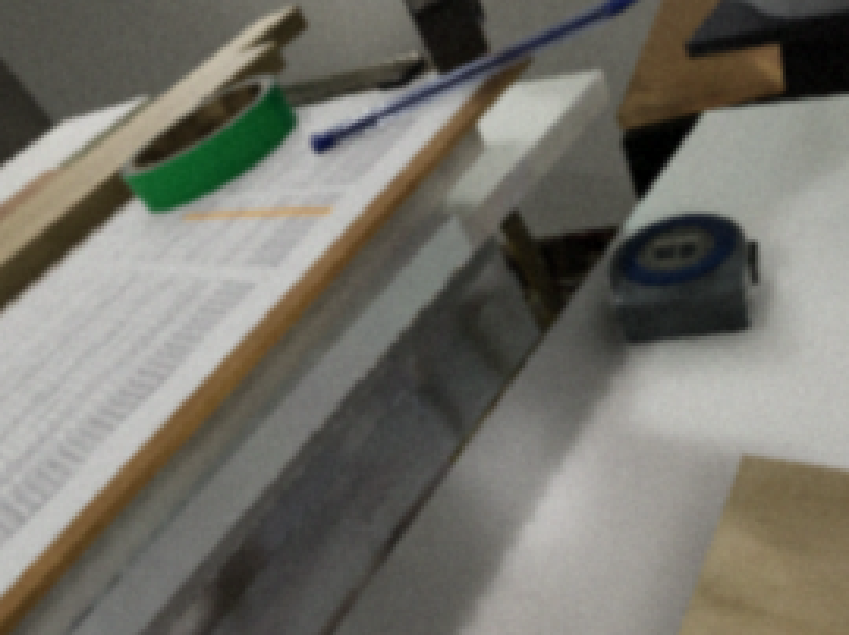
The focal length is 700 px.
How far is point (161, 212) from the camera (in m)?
0.359
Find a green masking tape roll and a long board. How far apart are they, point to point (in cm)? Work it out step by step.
Green masking tape roll: at (215, 158), depth ≈ 33.5 cm
Long board: at (117, 605), depth ≈ 20.1 cm
Offset across the image ≈ 17.1 cm
Depth offset = 33.5 - 20.1 = 13.4 cm
Total distance = sqrt(offset across the image^2 + depth offset^2) = sqrt(17.1^2 + 13.4^2) = 21.7 cm
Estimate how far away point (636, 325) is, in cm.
34.2
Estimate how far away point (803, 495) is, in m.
0.223
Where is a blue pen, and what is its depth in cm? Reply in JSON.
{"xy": [567, 26], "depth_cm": 26.8}
